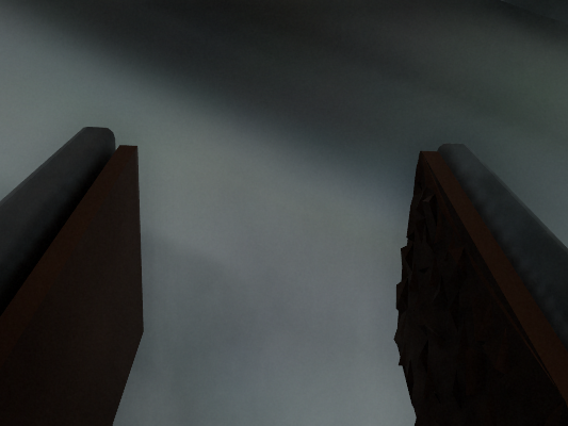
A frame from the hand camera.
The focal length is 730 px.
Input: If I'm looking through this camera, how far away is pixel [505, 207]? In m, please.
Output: 0.065
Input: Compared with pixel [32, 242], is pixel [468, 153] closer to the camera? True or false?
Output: false
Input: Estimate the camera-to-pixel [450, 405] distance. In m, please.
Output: 0.063
